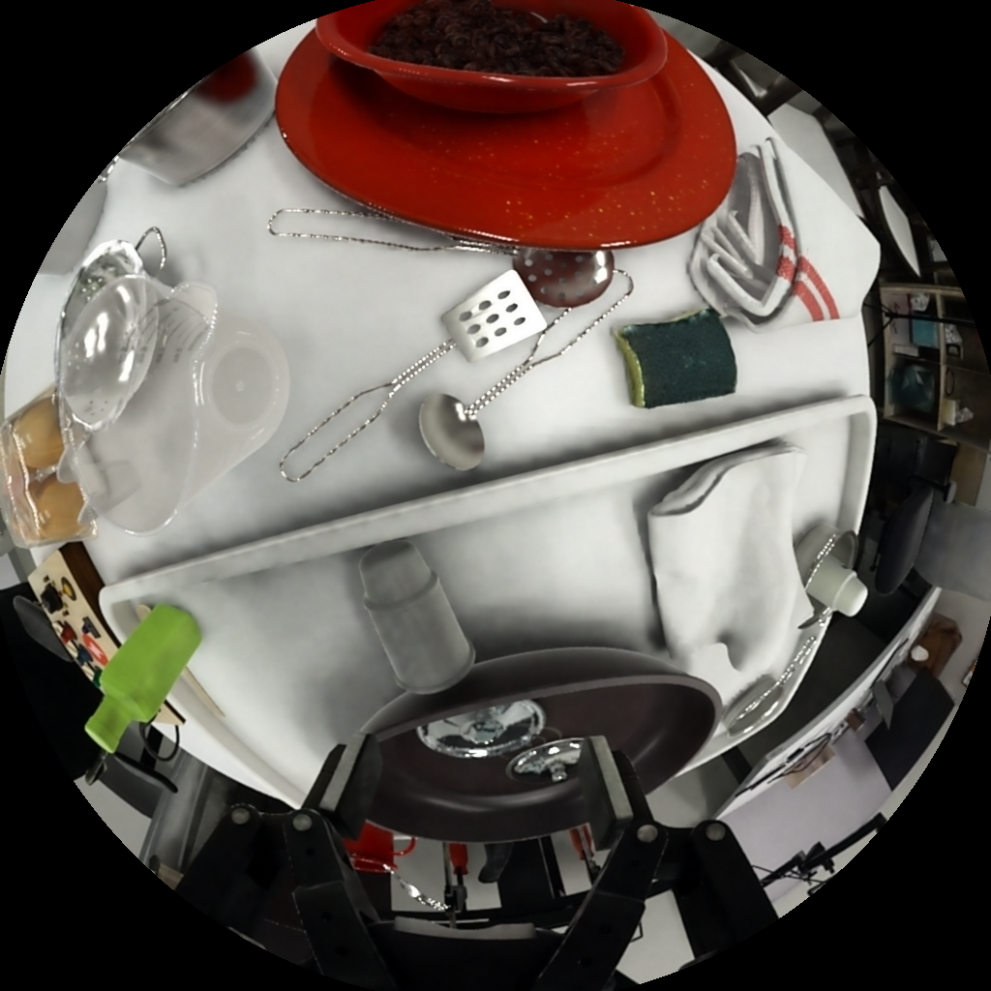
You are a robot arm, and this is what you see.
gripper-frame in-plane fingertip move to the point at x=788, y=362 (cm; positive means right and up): (21, 17)
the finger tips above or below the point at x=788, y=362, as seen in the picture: below
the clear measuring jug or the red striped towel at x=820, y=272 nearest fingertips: clear measuring jug
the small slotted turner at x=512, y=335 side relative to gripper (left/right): right
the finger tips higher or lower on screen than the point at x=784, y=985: higher
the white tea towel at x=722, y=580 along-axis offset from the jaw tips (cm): 8
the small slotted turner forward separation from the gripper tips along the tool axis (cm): 6
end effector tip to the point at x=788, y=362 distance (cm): 28
